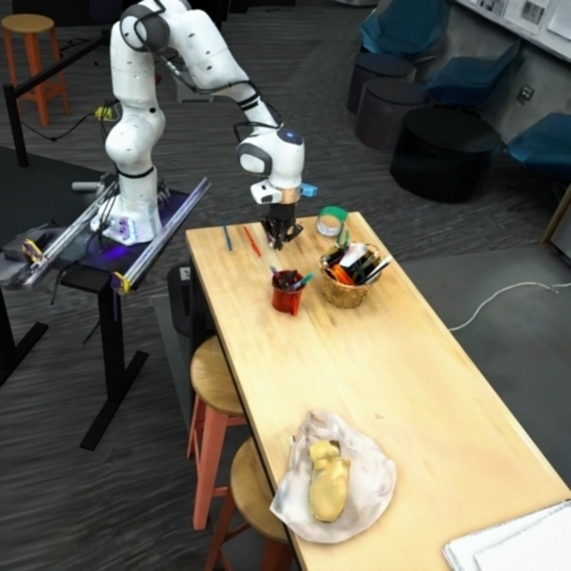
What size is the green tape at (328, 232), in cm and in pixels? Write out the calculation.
Physical span ≈ 9.7 cm
Opposite edges: (323, 234), (337, 207)
Apparent span = √((337 - 323)² + (234 - 207)²) = 30 px
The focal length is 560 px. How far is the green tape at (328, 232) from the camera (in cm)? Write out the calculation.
Depth = focal length × physical span / apparent span = 560 × 9.7 / 30 = 181.1 cm
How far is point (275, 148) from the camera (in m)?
1.392
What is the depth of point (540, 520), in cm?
107.6
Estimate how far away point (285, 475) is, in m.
1.116
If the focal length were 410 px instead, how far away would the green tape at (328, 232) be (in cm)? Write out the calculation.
Depth = focal length × physical span / apparent span = 410 × 9.7 / 30 = 132.6 cm
